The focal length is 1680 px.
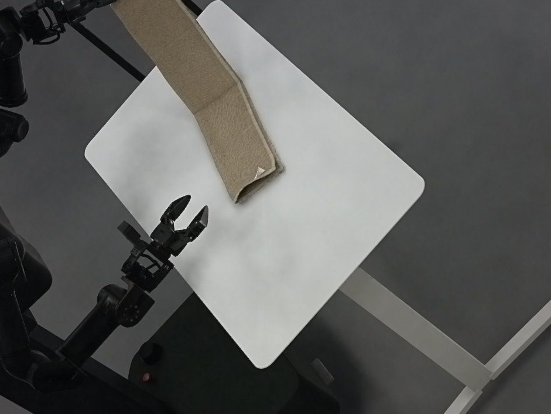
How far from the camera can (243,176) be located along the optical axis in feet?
14.333

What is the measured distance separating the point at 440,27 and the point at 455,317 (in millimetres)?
1098

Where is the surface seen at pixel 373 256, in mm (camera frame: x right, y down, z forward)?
(298, 150, 5088)

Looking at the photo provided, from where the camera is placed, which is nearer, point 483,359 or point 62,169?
point 483,359

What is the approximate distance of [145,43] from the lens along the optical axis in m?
4.565

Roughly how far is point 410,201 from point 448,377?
34.74 inches

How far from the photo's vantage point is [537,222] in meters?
4.753

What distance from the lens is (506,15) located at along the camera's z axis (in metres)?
5.251

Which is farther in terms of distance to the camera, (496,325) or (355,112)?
(355,112)

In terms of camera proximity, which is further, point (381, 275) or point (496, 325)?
point (381, 275)

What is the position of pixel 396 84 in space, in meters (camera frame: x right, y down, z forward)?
(0.390, -0.392, 5.408)

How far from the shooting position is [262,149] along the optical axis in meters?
4.371

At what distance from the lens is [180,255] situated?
4.386 meters

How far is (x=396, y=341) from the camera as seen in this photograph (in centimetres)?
486.0

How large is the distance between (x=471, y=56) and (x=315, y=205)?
1.304 meters

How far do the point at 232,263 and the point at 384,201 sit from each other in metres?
0.463

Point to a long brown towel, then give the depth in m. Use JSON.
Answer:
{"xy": [185, 56], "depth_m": 4.577}

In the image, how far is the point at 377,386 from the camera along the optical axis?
4.821 m
